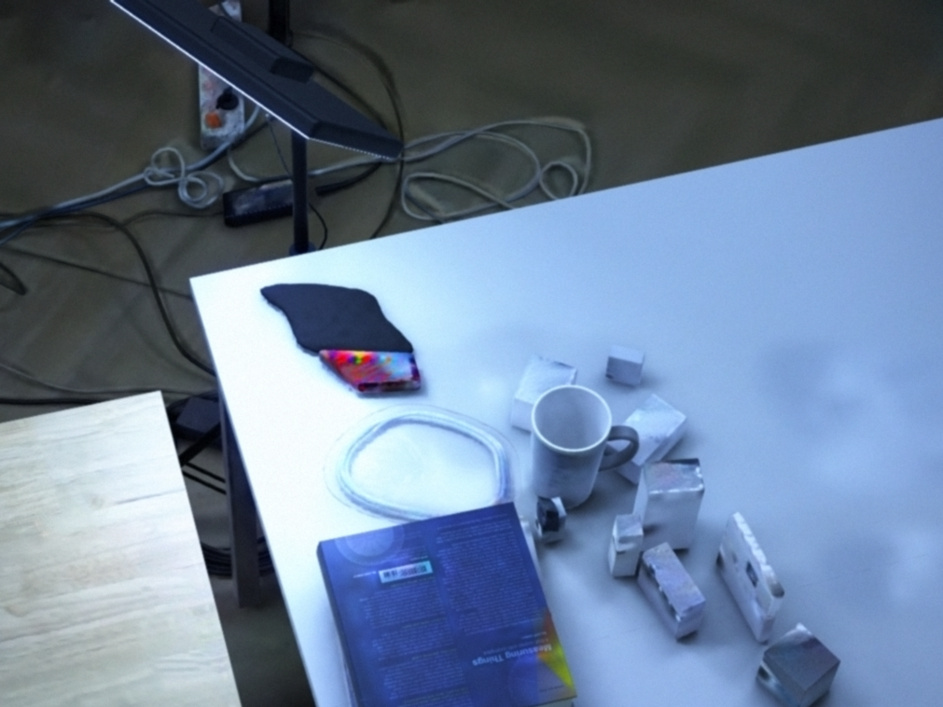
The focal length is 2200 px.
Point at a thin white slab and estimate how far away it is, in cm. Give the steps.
Pixel: (736, 565)
Opposite edges: (724, 530), (774, 622)
Size in pixels = sqrt((774 - 724)**2 + (622 - 530)**2) = 105 px
Real size ~ 11.0 cm
Depth = focal length * real size / size in pixels = 2200 * 11.0 / 105 = 230.5 cm
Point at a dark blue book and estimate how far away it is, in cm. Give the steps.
Pixel: (416, 619)
Opposite edges: (343, 655), (546, 601)
Size in pixels = sqrt((546 - 343)**2 + (655 - 601)**2) = 210 px
Real size ~ 21.8 cm
Depth = focal length * real size / size in pixels = 2200 * 21.8 / 210 = 228.4 cm
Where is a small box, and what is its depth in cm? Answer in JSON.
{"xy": [664, 583], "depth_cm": 232.1}
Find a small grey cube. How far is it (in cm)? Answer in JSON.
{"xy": [790, 660], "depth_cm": 227.7}
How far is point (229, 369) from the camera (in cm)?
252.2
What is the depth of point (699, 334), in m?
2.59
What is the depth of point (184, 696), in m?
2.32
